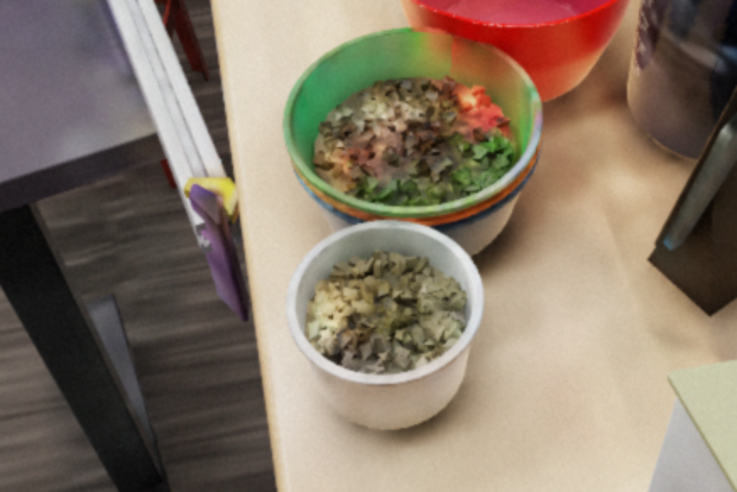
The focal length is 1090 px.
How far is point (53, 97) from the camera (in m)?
0.70
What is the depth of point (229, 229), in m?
0.62
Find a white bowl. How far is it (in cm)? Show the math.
Location: (357, 398)
Opposite edges: (348, 417), (410, 223)
Apparent span = sqrt((410 - 348)^2 + (417 - 223)^2) = 204 px
Actual span ≈ 9.0 cm
Distance from the camera = focal length * actual span / apparent span = 1090 * 9.0 / 204 = 48.1 cm
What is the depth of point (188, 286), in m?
1.82
